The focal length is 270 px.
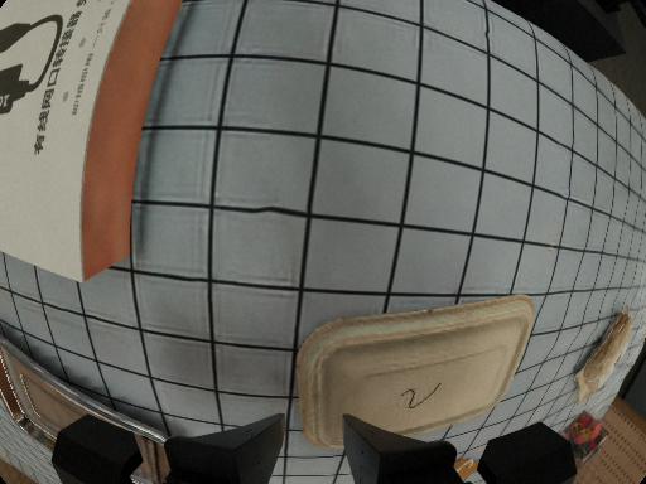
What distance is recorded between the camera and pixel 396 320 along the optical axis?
147mm

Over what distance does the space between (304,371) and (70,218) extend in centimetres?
14.3

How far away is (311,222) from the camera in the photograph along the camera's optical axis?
0.433ft

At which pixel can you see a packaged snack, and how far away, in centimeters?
[593,374], 18.3 centimeters

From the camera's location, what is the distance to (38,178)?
0.228 feet

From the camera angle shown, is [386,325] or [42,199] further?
[386,325]

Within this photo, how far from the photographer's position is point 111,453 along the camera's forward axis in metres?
0.05

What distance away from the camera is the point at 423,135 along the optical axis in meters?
0.13

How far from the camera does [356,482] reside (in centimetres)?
9.1

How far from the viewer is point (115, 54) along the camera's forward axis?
68 mm

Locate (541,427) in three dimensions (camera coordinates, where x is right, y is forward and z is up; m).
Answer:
(0.080, 0.061, -0.068)

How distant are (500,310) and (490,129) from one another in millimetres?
116

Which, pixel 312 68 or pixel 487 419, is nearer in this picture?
pixel 312 68

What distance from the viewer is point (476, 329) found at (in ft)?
0.51

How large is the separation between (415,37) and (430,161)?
0.07m

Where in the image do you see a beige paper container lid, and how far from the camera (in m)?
(490, 337), 0.153 m

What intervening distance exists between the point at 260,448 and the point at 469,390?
0.511 ft

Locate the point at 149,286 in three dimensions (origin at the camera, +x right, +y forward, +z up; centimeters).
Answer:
(-9.5, 12.9, -2.5)

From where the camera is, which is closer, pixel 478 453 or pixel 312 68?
pixel 312 68
